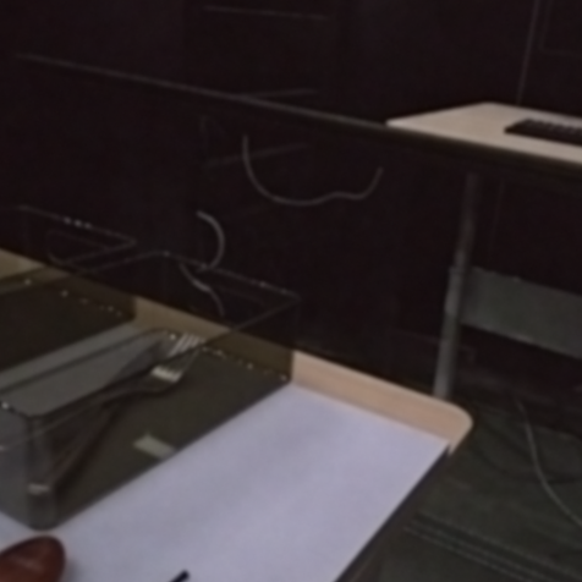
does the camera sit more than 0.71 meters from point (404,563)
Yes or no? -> yes
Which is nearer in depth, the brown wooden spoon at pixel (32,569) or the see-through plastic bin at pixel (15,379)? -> The brown wooden spoon is the nearer one.
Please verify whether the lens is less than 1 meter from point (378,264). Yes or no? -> no
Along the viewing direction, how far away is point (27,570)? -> Looks like 0.37 meters.
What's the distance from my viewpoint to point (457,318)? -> It's about 1.74 meters away.
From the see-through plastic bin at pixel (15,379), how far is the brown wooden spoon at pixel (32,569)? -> 0.21 meters or so.
